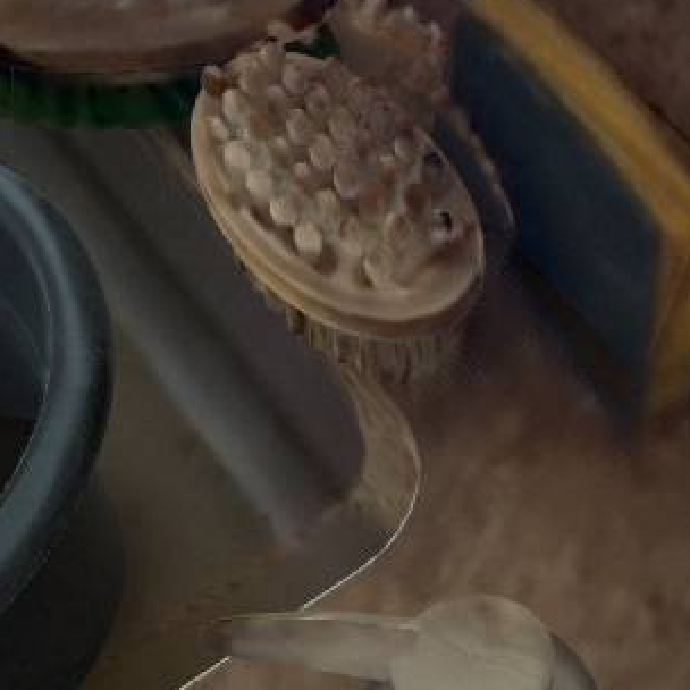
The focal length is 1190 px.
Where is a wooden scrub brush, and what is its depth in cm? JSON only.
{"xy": [37, 10], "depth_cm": 37.6}
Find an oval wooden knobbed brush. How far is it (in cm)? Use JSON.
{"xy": [382, 253], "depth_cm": 30.5}
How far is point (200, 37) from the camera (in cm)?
37.4
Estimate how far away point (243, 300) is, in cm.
43.8
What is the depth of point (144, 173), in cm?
47.0
